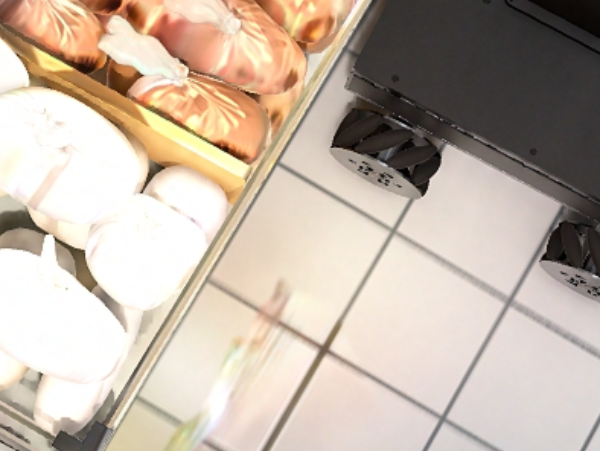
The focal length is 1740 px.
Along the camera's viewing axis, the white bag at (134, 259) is 174 cm out.
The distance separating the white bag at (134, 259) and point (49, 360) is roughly 13 cm.
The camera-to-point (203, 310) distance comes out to 263 cm.
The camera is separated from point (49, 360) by 172 cm.
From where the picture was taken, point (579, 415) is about 265 cm away.
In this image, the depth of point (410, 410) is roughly 263 cm.
